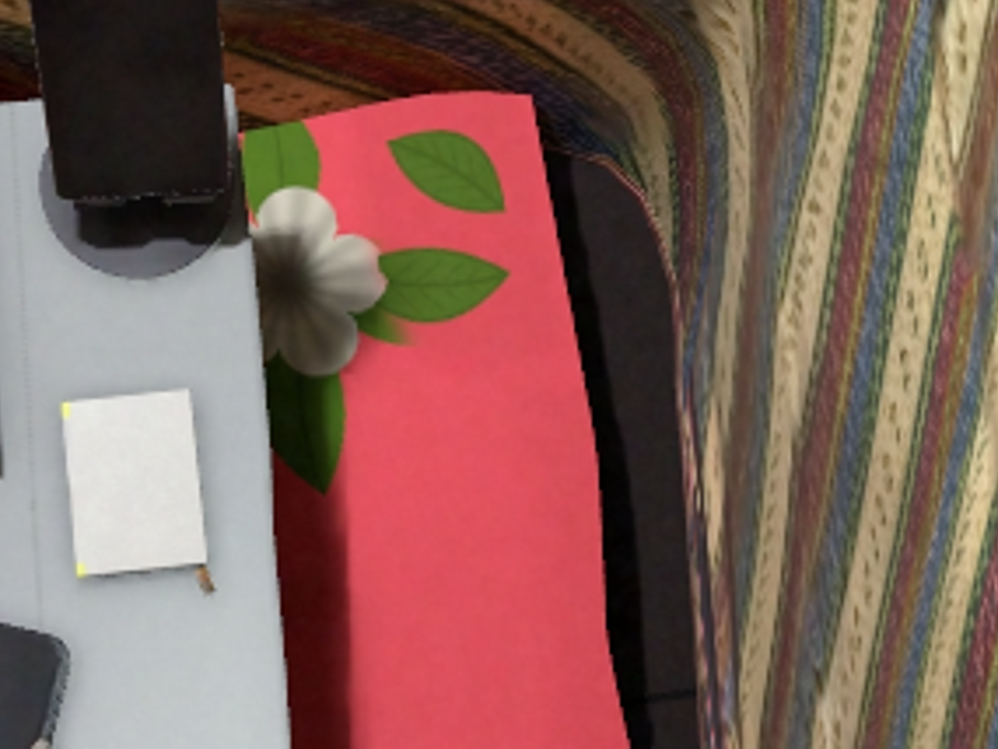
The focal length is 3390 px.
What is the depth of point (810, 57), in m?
1.355
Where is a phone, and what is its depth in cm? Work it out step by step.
Pixel: (148, 82)
Edge pixels: (39, 75), (223, 63)
Size in pixels = sqrt((223 - 39)**2 + (75 - 63)**2) = 184 px
Physical size ~ 7.2 cm
Distance from the camera = focal length * physical size / size in pixels = 3390 * 7.2 / 184 = 132.7 cm
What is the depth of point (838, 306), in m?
1.325
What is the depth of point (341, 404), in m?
1.596
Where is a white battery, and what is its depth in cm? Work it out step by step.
Pixel: (152, 484)
Edge pixels: (126, 395), (144, 569)
Size in pixels = sqrt((144 - 126)**2 + (569 - 395)**2) = 175 px
Physical size ~ 7.2 cm
Distance from the camera = focal length * physical size / size in pixels = 3390 * 7.2 / 175 = 139.5 cm
